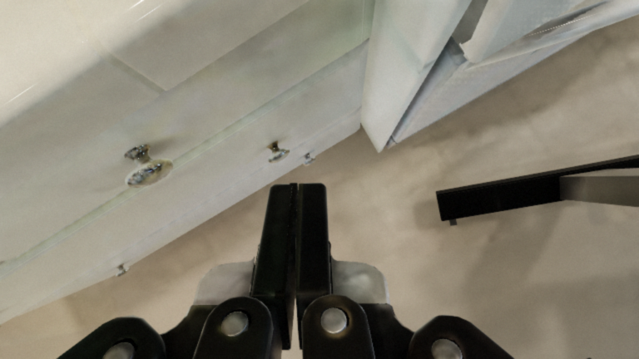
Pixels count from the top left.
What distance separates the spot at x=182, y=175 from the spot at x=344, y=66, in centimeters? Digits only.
19.0
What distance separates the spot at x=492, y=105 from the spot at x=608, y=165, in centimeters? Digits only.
28.7
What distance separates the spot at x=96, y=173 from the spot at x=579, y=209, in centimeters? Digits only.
107.6
